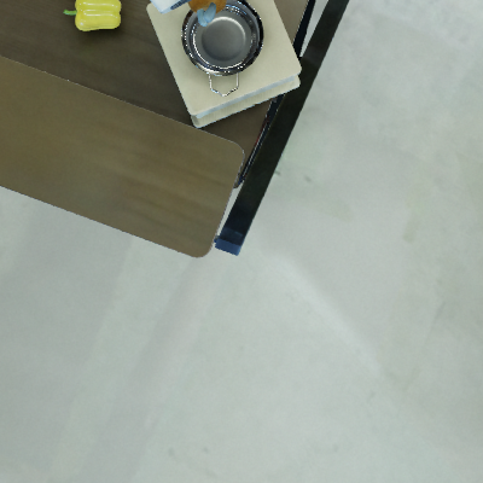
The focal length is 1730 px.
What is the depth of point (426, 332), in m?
2.928
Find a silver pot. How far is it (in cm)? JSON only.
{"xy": [232, 44], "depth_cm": 212.7}
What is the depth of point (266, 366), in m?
2.923
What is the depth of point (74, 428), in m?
2.914
